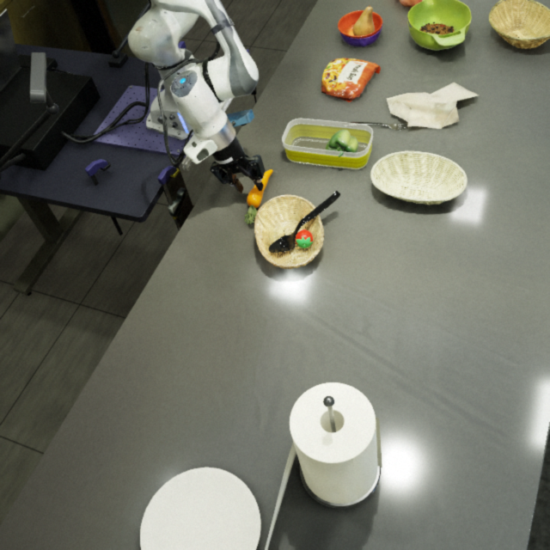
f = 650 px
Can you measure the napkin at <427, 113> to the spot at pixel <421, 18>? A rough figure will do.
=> 0.4 meters
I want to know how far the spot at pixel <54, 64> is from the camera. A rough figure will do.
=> 2.4 meters
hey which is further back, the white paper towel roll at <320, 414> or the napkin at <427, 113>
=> The napkin
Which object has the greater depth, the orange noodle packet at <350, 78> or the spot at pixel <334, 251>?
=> The orange noodle packet at <350, 78>
